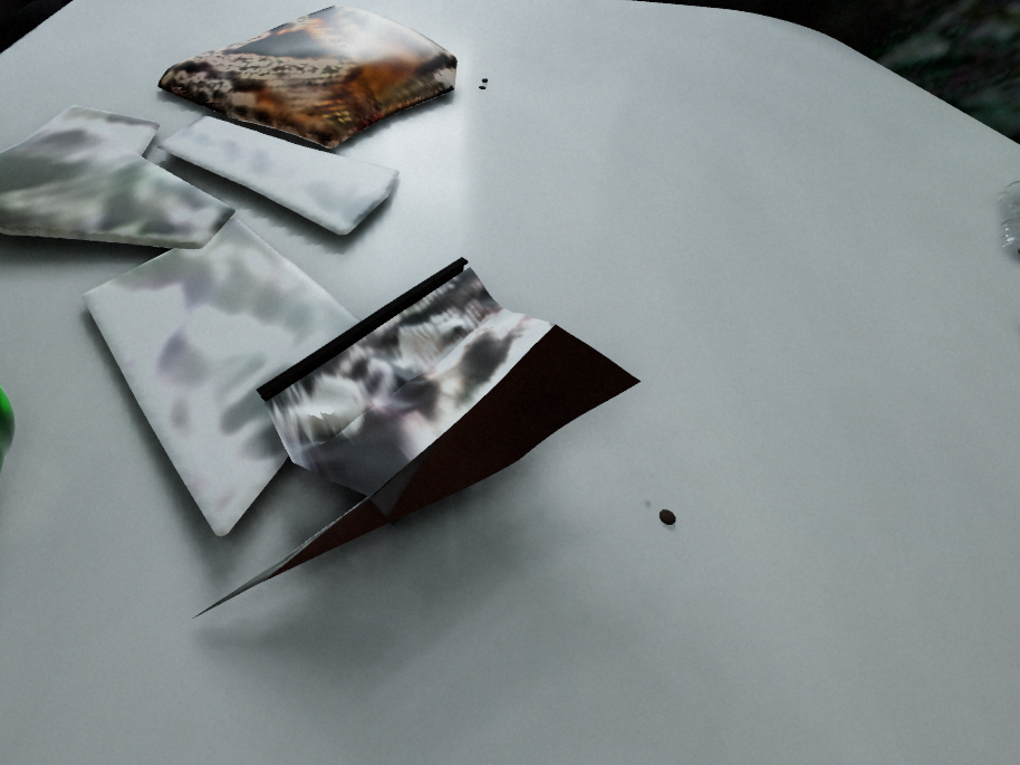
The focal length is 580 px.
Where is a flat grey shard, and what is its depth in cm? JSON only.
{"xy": [121, 190], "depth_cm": 26.6}
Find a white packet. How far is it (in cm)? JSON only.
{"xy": [288, 174], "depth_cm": 29.9}
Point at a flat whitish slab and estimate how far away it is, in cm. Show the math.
Pixel: (171, 331)
Endpoints: (146, 418), (343, 306)
Size in the image = sqrt((343 - 146)**2 + (418 - 306)**2) = 227 px
True size ~ 8.1 cm
Distance = focal length * true size / size in the image = 580 * 8.1 / 227 = 20.7 cm
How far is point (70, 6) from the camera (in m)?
0.468
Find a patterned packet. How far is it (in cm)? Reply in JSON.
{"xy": [301, 96], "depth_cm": 34.7}
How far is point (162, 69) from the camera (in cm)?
39.5
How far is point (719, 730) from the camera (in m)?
0.141
